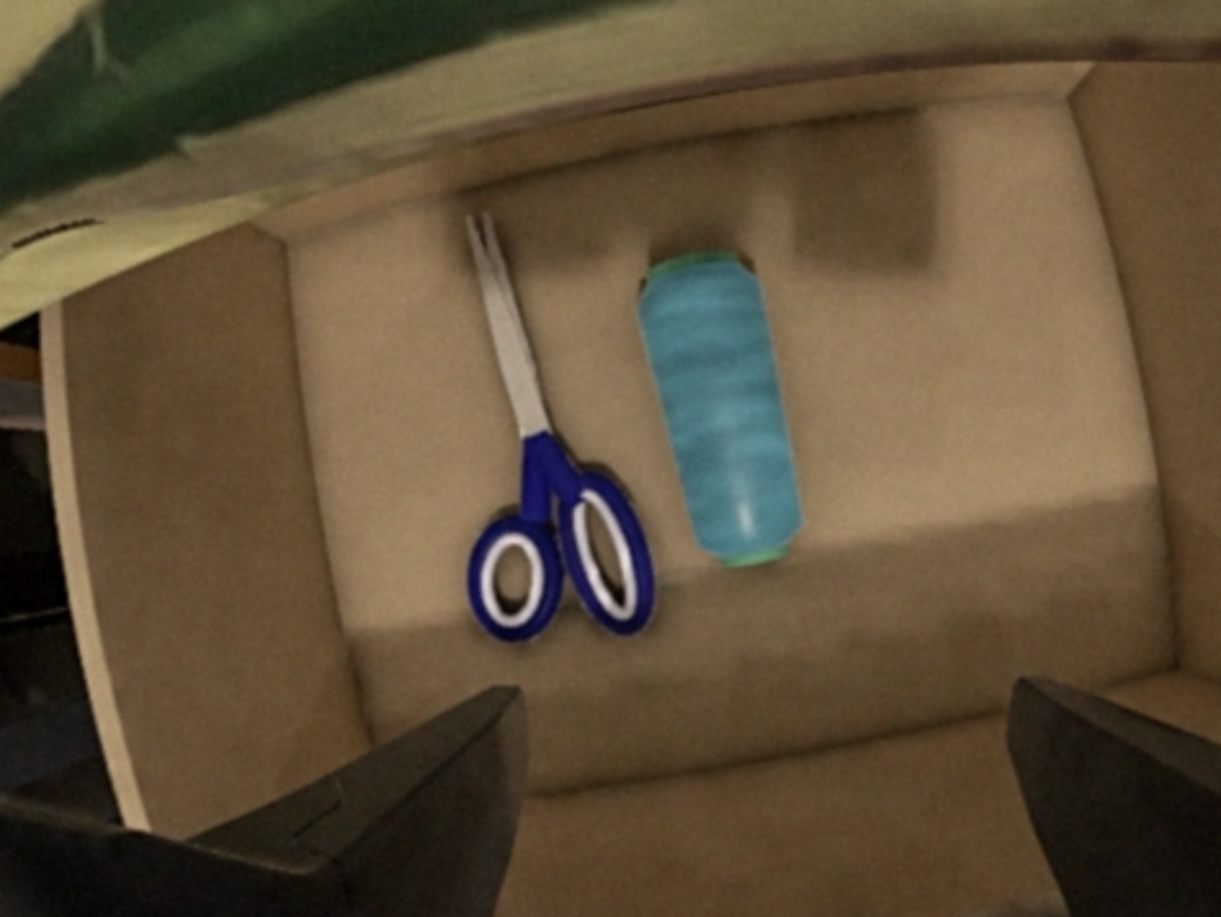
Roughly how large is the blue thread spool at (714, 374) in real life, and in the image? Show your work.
Actual span: about 12.1 cm
Opposite edges: (690, 255), (752, 563)
Span in the image = sqrt((752 - 690)^2 + (563 - 255)^2) = 314 px
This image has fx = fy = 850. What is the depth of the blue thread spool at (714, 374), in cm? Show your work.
Distance from the camera = focal length * actual span / span in the image = 850 * 12.1 / 314 = 32.8 cm
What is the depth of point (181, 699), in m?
0.238
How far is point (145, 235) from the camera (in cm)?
15.3
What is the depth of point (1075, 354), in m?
0.350
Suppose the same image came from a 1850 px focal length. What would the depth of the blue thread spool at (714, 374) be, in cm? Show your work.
Distance from the camera = focal length * actual span / span in the image = 1850 * 12.1 / 314 = 71.3 cm
